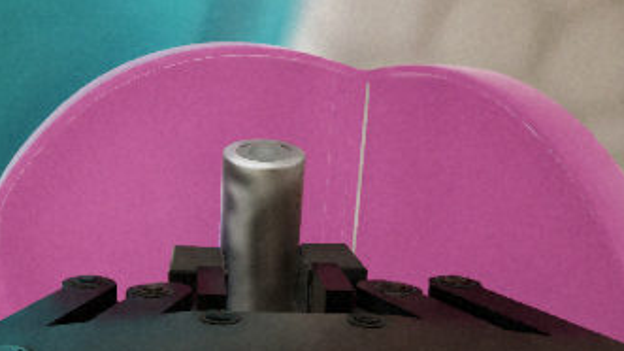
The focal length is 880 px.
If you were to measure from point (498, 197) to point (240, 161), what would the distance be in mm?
43

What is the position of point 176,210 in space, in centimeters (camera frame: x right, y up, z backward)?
(-2.6, -0.7, -16.7)

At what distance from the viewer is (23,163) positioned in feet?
0.467

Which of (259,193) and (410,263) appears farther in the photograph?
(410,263)

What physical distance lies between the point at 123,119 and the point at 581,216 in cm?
7.8

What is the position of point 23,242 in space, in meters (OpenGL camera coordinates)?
(-0.053, -0.012, -0.158)

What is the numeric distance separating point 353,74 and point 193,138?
1.23 inches

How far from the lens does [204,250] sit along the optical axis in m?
0.142

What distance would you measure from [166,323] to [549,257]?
0.231 feet

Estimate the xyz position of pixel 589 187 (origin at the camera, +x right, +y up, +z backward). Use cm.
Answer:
(3.5, -0.2, -12.0)

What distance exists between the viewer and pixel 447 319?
0.111 m

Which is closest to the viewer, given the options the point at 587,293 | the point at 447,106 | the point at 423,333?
the point at 423,333

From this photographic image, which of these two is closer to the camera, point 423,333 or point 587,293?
point 423,333

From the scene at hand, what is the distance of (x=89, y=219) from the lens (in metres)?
0.161

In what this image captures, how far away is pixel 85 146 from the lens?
0.156m

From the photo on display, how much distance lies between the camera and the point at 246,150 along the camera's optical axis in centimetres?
14.4

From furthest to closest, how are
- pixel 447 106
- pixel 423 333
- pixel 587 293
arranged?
pixel 447 106
pixel 587 293
pixel 423 333

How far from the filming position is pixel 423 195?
166mm

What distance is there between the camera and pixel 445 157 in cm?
16.0

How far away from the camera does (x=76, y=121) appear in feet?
0.503

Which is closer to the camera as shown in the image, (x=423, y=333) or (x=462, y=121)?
(x=423, y=333)

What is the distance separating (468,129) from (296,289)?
1.57 inches

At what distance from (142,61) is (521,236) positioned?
0.068 meters
